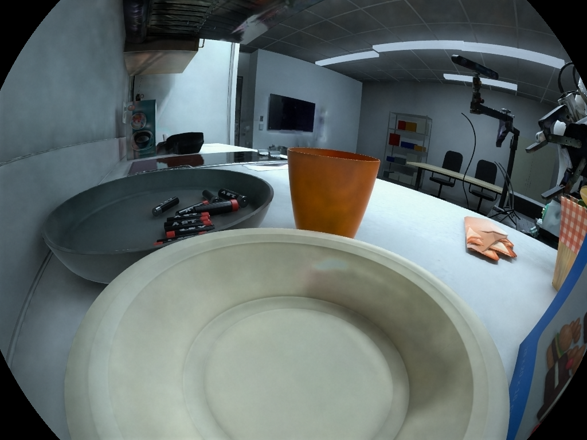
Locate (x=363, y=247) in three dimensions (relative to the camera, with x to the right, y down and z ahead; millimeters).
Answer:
(39, 15, 117)

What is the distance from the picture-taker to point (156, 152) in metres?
0.763

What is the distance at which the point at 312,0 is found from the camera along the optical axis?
1.485ft

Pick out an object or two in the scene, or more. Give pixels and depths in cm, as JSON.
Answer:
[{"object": "orange cup", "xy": [315, 181], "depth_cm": 14.9}, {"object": "peach cloth", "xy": [487, 232], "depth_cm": 21.9}, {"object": "battery", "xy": [210, 207], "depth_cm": 21.7}]

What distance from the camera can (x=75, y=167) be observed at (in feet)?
0.694

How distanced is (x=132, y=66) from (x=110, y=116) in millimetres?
567

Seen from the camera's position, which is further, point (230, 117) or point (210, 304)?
point (230, 117)

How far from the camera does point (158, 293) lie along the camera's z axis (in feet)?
0.254

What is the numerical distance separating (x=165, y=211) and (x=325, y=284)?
203 mm

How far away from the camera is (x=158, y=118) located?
1.169m

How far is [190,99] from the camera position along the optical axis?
4.117 feet

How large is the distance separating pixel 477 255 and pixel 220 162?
59.9 cm

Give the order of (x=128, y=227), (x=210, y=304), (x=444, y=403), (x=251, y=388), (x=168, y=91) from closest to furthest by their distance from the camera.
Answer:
(x=444, y=403)
(x=251, y=388)
(x=210, y=304)
(x=128, y=227)
(x=168, y=91)

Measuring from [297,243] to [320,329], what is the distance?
4.9cm

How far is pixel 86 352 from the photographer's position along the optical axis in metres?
0.036

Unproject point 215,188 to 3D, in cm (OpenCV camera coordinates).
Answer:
(-11.5, -4.7, 30.9)

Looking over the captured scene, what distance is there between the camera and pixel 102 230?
17.1cm

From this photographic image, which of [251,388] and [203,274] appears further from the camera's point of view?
[203,274]
